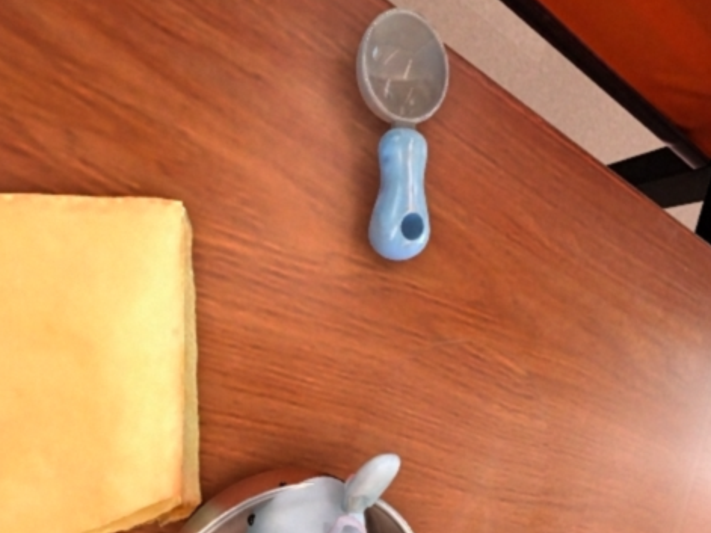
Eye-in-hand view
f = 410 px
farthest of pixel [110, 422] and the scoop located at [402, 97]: the scoop located at [402, 97]
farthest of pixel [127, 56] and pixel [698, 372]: pixel [698, 372]
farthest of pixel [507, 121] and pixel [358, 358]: pixel [507, 121]
